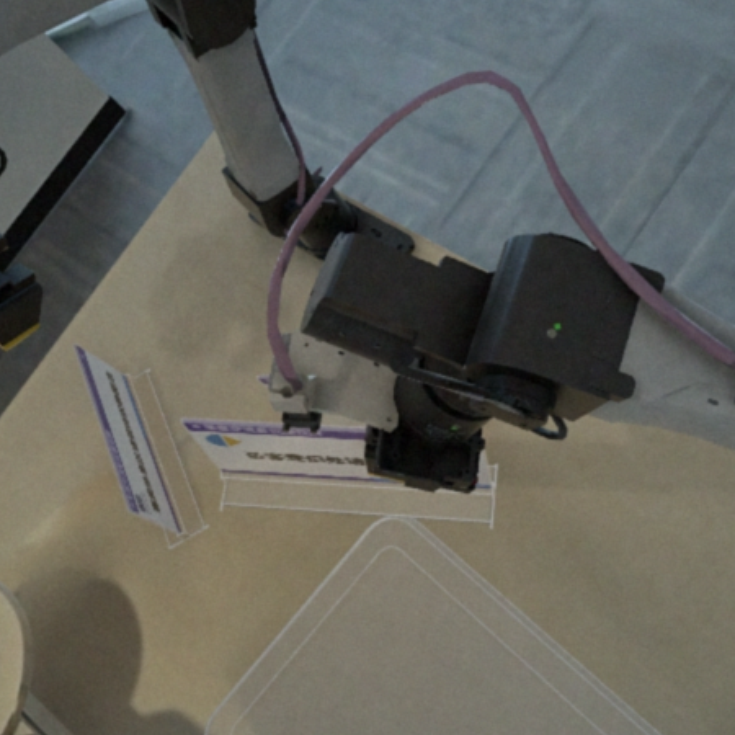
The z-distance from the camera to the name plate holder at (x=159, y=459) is 120 cm.
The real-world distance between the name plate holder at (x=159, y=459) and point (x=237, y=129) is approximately 37 cm.
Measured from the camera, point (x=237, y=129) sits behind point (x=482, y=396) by 49 cm.
